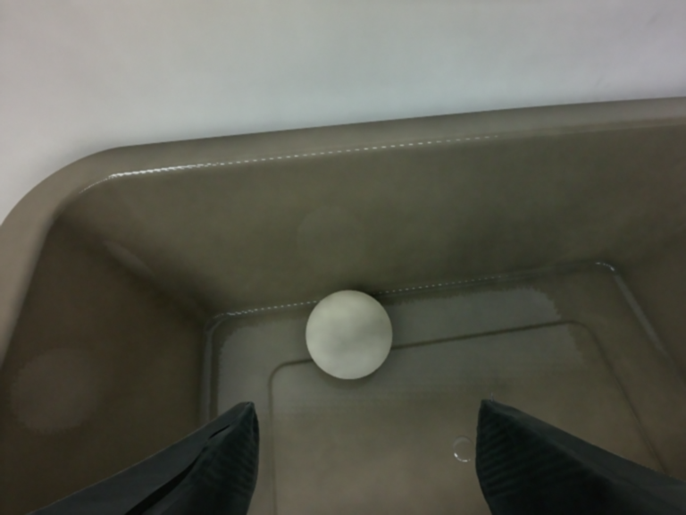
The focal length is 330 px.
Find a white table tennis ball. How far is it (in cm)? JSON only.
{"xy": [341, 325], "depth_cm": 13.7}
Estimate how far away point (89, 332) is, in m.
0.11
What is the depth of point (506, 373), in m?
0.17
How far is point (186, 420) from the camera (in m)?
0.15
